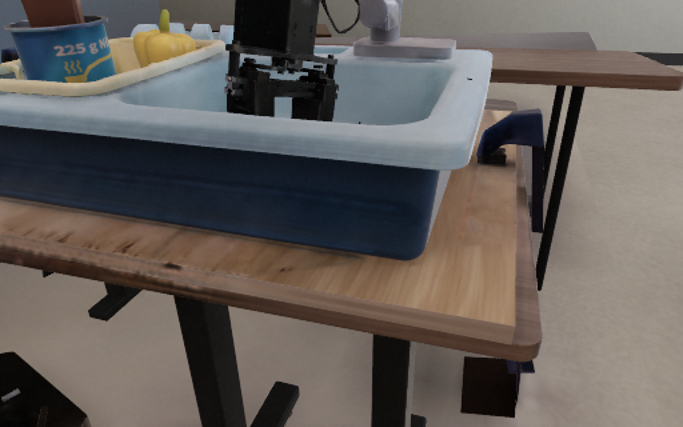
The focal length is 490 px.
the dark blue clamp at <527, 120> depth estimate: 0.402 m.
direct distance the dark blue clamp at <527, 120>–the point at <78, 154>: 0.339 m.
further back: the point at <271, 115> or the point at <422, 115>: The point at <422, 115>.
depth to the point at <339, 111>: 0.438 m.
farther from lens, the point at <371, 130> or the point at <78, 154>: The point at <78, 154>.
